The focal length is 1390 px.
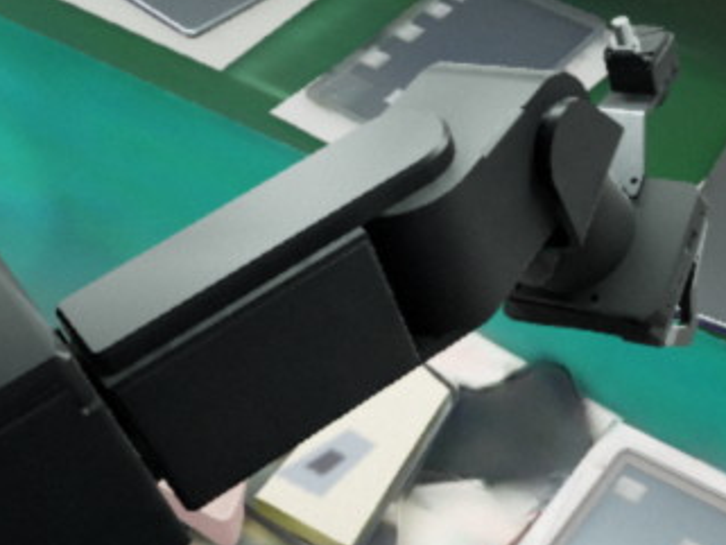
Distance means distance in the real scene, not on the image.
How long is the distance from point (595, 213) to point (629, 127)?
0.232ft

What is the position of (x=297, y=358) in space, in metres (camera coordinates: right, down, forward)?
(-0.022, 0.030, 0.488)

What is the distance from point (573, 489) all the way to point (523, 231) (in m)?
0.438

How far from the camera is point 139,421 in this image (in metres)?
0.468

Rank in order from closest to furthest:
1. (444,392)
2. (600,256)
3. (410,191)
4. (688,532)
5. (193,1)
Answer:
(410,191), (600,256), (688,532), (444,392), (193,1)

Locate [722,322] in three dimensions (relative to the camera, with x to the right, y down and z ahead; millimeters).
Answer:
(278, 37, 1054)

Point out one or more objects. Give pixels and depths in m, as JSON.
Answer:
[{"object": "dark grey cloth", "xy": [543, 401], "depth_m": 0.982}]

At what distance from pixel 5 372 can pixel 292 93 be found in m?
0.892

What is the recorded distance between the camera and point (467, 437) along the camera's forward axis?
96.2 centimetres

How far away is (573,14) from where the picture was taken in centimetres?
135.6

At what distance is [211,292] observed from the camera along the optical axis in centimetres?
47.0

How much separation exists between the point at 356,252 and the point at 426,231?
0.029 m

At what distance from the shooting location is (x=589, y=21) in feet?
4.420

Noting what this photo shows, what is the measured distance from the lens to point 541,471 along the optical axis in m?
0.938

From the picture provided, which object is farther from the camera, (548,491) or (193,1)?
(193,1)

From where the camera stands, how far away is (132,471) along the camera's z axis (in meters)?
0.456

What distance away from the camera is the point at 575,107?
530mm

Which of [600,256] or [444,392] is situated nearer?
[600,256]
